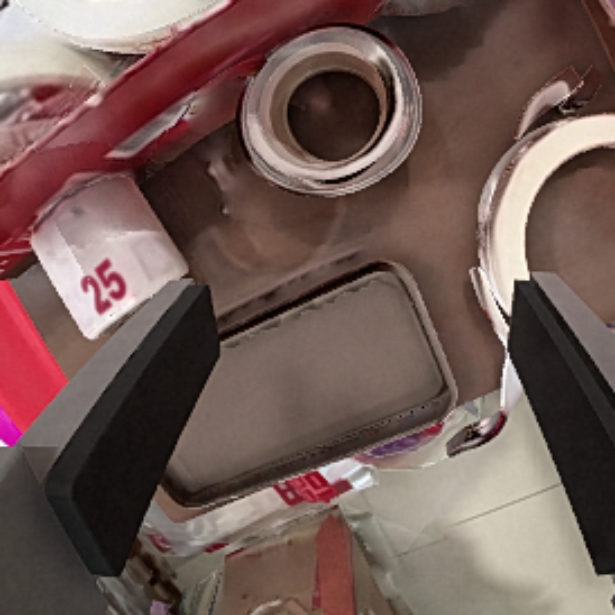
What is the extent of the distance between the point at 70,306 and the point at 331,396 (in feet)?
0.374

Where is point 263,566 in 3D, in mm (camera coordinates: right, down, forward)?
(-105, 523, 961)

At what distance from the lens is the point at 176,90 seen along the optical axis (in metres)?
0.147

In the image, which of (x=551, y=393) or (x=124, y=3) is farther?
(x=124, y=3)

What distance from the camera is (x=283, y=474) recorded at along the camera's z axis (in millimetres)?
224

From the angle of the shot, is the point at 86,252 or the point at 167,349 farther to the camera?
the point at 86,252

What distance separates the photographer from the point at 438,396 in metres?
0.212

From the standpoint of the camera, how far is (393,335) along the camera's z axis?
20.8cm

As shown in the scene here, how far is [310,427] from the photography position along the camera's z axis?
0.224 metres

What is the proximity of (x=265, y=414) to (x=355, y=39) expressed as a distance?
0.512ft

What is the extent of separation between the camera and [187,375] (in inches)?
2.67

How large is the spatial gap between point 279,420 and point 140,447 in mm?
177

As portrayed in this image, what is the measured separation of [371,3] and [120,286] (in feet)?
0.422

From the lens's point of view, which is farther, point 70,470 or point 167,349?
point 167,349

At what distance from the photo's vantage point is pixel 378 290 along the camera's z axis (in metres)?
0.204

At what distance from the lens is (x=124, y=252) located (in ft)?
0.574

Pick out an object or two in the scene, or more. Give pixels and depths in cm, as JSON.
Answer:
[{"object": "small roll", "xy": [353, 43], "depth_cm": 14.1}, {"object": "small white container", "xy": [97, 218], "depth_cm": 17.2}, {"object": "grey brown phone case", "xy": [279, 384], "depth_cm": 22.1}]

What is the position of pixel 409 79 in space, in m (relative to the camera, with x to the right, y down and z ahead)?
(0.028, -0.070, 0.144)
